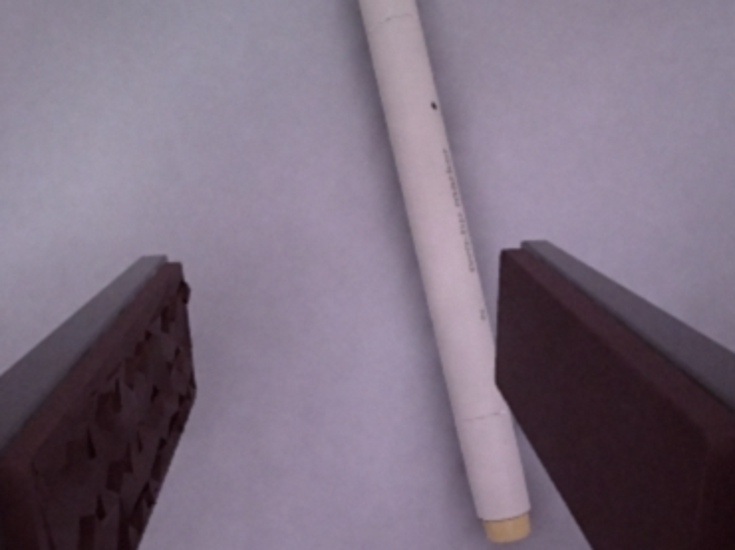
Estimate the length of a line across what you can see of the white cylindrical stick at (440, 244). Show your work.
Real size ≈ 1.2 cm
Edge pixels: (415, 250), (469, 238)
Apparent size = √((469 - 415)² + (250 - 238)²) = 55 px
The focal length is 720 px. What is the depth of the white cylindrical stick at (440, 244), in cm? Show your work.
Depth = focal length × real size / apparent size = 720 × 1.2 / 55 = 15.7 cm
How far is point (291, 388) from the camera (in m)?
0.17
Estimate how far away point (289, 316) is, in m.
0.17
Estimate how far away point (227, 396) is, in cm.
16.8
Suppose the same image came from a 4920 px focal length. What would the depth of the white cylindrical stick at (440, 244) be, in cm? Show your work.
Depth = focal length × real size / apparent size = 4920 × 1.2 / 55 = 107.3 cm
